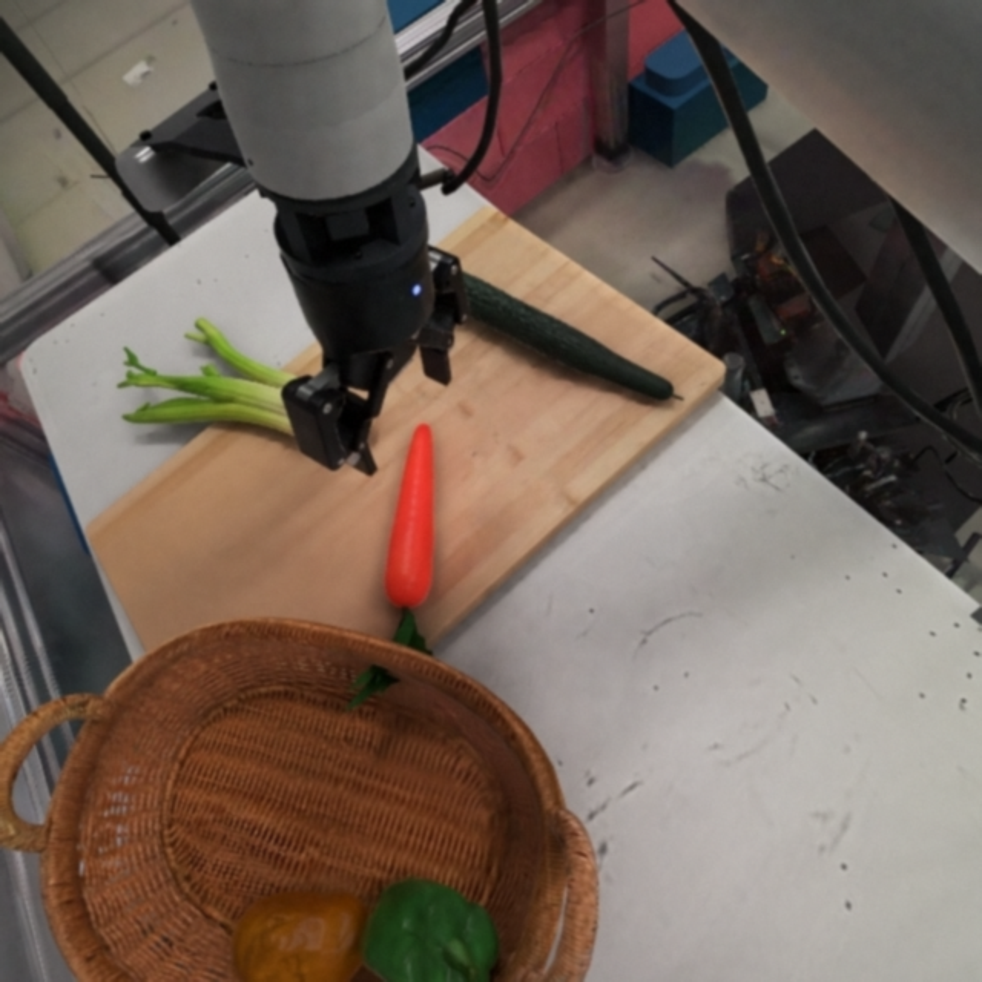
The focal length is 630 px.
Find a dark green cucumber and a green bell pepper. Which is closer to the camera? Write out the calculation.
Dark green cucumber: at (559, 347), depth ≈ 58.6 cm
Green bell pepper: at (454, 935), depth ≈ 38.9 cm
Depths: 38.9 < 58.6
Answer: green bell pepper
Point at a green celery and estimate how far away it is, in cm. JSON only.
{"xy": [269, 387], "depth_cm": 65.0}
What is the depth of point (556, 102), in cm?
139.3
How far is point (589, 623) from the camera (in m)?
0.525
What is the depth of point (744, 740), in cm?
46.4
